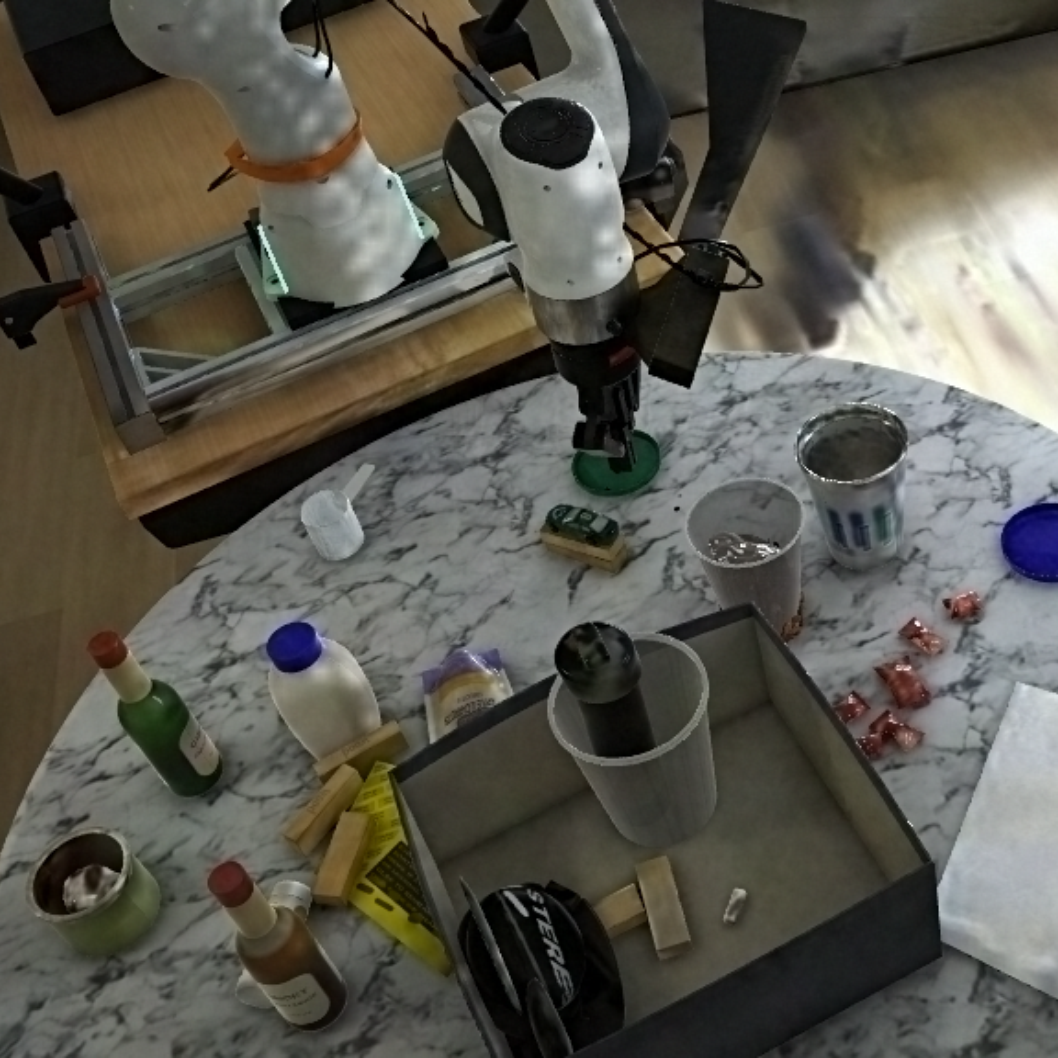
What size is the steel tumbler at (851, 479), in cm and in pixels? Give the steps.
True size ~ 14.5 cm
Edge pixels: (851, 402), (851, 568)
Size in the image = 568 - 402 = 166 px
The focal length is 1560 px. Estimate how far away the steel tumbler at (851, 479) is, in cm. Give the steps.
Depth = focal length * true size / size in the image = 1560 * 14.5 / 166 = 136.3 cm
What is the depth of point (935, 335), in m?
2.70
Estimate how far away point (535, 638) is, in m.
1.36
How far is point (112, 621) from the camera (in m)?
2.50
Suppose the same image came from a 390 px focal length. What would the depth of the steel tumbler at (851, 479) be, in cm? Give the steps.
Depth = focal length * true size / size in the image = 390 * 14.5 / 166 = 34.1 cm
